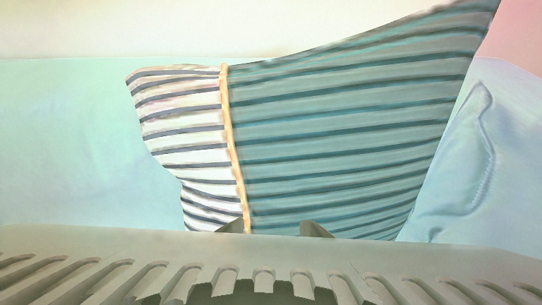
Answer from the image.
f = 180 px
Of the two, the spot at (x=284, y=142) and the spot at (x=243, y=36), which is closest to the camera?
The nearer one is the spot at (x=284, y=142).
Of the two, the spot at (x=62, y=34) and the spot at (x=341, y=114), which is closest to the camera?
The nearer one is the spot at (x=341, y=114).
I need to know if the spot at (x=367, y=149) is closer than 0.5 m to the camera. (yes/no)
Yes
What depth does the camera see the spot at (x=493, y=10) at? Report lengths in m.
The camera is 0.195 m from the spot at (x=493, y=10).
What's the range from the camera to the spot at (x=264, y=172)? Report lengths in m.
Roughly 0.250 m.
